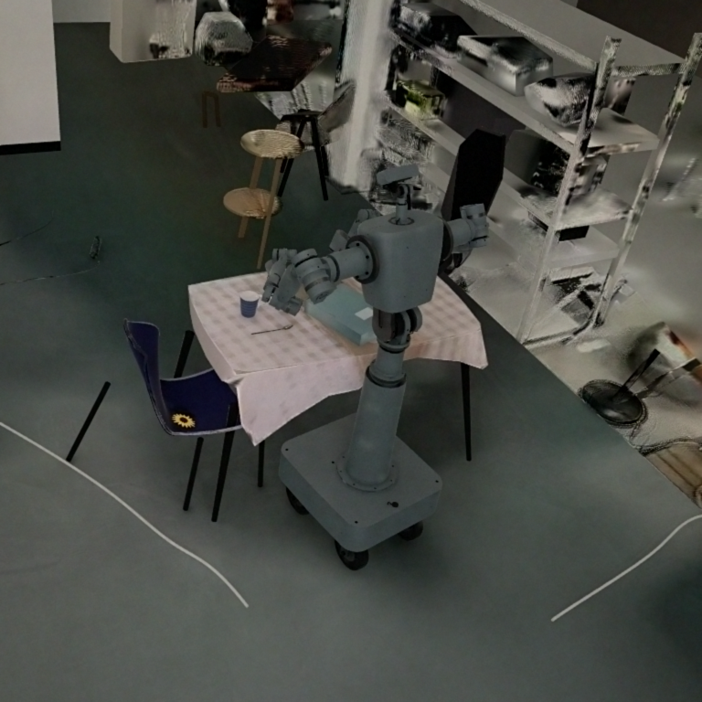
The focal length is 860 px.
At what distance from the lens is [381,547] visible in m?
3.70

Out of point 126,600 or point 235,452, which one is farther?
point 235,452

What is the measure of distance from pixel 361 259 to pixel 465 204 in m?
1.99

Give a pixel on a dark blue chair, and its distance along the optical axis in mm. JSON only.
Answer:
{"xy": [204, 391], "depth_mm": 3672}

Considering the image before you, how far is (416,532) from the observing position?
364.2 centimetres

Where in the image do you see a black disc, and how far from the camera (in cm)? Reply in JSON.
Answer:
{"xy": [611, 396], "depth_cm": 477.8}

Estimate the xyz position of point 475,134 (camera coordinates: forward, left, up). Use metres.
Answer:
(4.696, -0.680, 1.178)

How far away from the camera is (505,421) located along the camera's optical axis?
4.51 metres

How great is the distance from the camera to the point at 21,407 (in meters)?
4.09

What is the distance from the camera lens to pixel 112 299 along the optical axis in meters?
4.91

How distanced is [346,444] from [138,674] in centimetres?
121.5

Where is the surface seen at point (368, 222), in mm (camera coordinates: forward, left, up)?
(2933, -61, 437)

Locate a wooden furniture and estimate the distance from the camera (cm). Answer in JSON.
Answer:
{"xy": [258, 207], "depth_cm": 528.9}

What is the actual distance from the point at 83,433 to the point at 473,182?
7.854 feet

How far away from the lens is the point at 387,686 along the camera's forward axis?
3.16m

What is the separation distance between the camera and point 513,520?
12.913 ft

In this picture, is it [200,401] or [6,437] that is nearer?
[200,401]

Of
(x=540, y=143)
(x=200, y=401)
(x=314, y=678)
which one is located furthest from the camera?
(x=540, y=143)

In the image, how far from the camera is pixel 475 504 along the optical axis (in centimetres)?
398.8

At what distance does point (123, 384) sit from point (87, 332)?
49.0 cm
